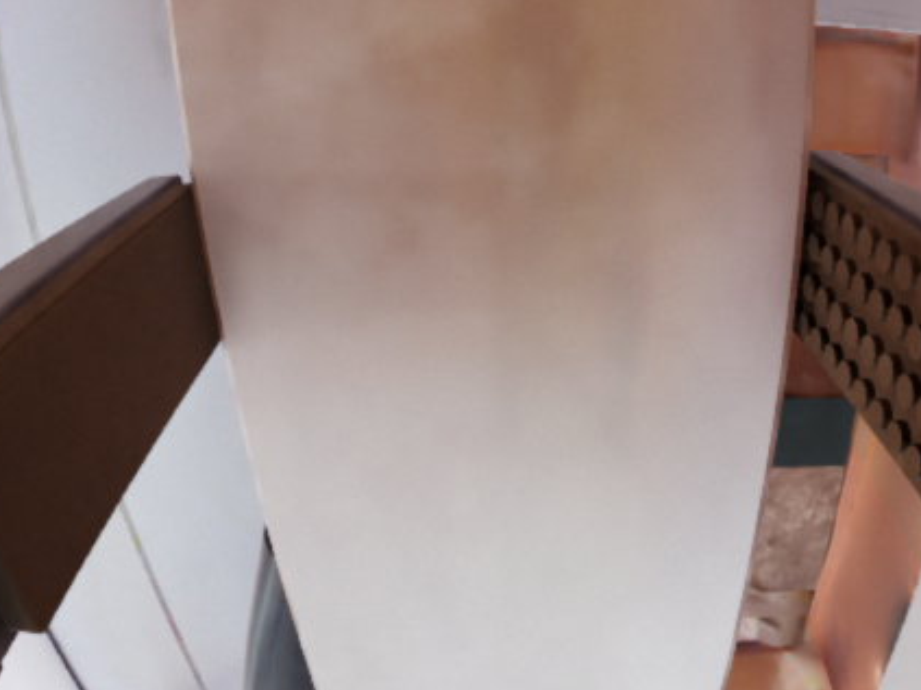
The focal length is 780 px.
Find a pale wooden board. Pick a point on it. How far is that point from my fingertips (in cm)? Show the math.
Where the fingertips would meet: pixel (495, 220), depth ≈ 10.1 cm
Pale wooden board: pixel (567, 127), depth ≈ 7.8 cm
Forward = object depth - fingertip depth = 7.8 - 10.1 = -2.3 cm
Right of the fingertips ≈ 0.7 cm
Down from the fingertips ≈ -0.7 cm
Total distance = √(forward² + right² + down²) = √((-2.3)² + 0.7² + (-0.7)²) = 2.5 cm
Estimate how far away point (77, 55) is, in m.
0.188
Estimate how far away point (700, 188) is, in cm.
7.9
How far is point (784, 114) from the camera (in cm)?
7.5
